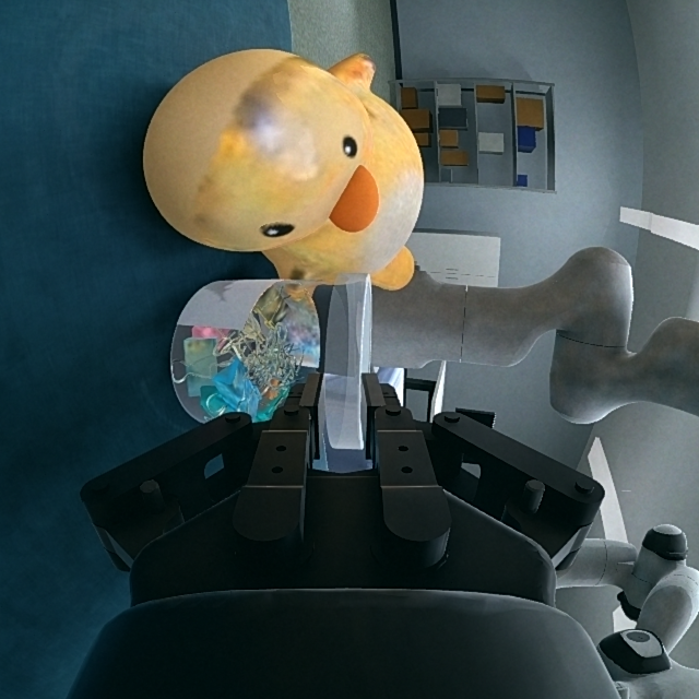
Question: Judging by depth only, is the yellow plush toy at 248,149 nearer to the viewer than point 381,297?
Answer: yes

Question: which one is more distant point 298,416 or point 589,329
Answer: point 589,329

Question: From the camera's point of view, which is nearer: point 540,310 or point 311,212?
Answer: point 311,212

